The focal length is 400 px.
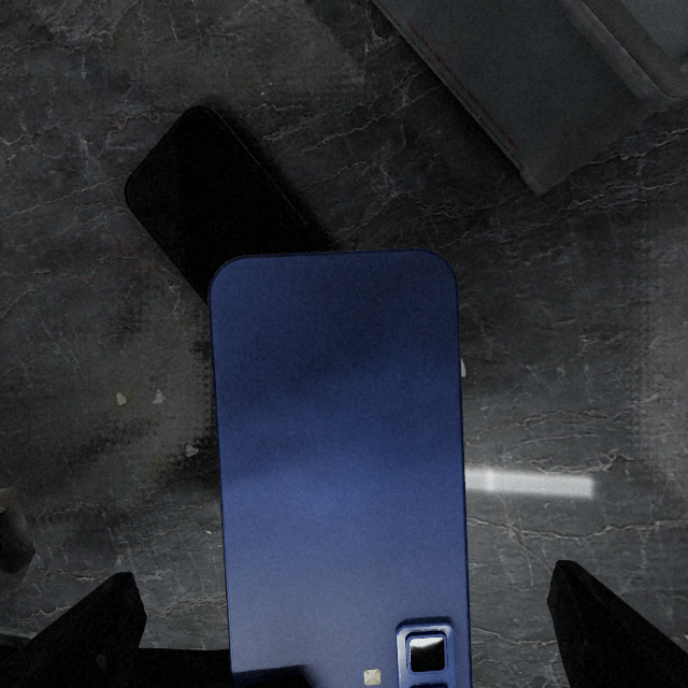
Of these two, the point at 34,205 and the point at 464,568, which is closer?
the point at 464,568

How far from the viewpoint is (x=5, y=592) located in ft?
0.400

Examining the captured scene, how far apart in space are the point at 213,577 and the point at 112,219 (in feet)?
0.820

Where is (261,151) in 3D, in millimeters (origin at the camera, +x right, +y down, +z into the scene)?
(-46, -107, 223)

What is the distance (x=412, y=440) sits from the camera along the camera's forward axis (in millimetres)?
116

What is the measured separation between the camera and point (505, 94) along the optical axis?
150 millimetres

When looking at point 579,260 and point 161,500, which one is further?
point 161,500

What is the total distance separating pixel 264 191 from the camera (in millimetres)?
215

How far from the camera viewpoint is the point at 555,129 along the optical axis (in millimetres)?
138

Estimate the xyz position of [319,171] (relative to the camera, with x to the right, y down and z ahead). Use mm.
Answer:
(-13, -94, 218)

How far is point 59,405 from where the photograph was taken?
11.21 inches

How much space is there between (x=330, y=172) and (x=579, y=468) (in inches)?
8.23

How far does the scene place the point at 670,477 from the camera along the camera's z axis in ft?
0.682

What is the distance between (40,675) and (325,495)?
0.068 m

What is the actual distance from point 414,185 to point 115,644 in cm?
21.0

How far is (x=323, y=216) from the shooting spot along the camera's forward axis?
0.222m

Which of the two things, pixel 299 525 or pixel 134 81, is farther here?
pixel 134 81

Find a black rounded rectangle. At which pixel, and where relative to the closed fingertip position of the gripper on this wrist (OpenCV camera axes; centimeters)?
(299, 220), offset (-2.3, -12.3, 12.3)

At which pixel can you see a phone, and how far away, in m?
[386, 587], 0.117 m
